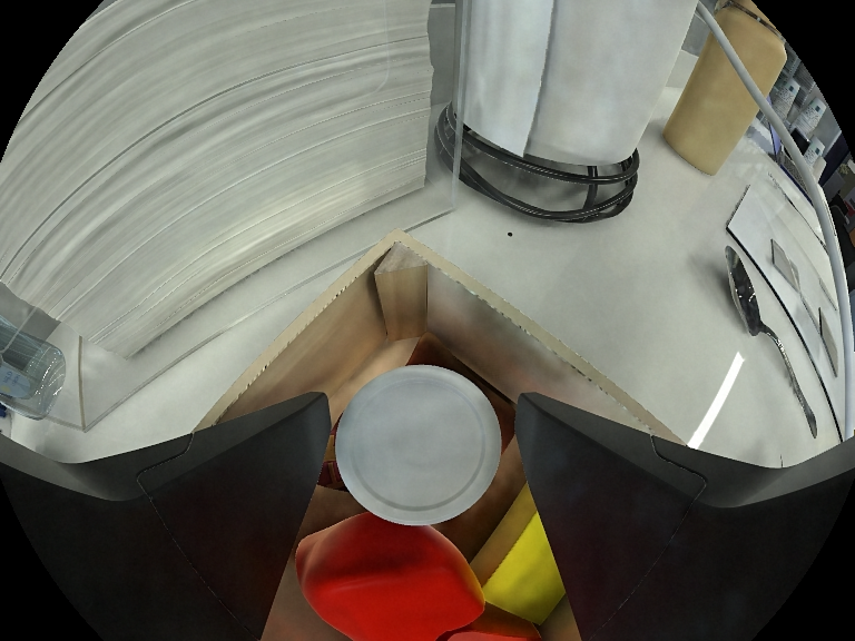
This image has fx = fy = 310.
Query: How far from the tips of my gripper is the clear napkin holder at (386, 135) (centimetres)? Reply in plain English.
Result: From the end effector fingertips to the clear napkin holder at (386, 135) it is 11.5 cm.
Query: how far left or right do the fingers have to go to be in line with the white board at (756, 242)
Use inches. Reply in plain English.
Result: The left-right offset of the white board at (756, 242) with respect to the end effector is 13.7 in to the right.
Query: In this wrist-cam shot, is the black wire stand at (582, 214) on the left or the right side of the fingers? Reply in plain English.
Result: To grasp the black wire stand at (582, 214), the jaws have to slide right.
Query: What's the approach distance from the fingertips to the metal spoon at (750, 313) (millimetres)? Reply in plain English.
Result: Ignoring sideways offset, the metal spoon at (750, 313) is ahead of the fingertips along the gripper's pointing direction by 91 mm.
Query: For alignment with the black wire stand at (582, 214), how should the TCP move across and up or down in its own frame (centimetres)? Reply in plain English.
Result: The in-plane displacement from the gripper axis to the black wire stand at (582, 214) amounts to 9.7 cm to the right and 6.6 cm up.
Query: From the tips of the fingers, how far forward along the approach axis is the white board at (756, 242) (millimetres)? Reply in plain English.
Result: Moving straight along its axis, the tool tip reaches the level of the white board at (756, 242) after 139 mm.
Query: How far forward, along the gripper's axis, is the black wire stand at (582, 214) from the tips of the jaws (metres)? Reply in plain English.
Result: The black wire stand at (582, 214) lies ahead of the gripper tips, along the gripper axis, by 0.114 m.
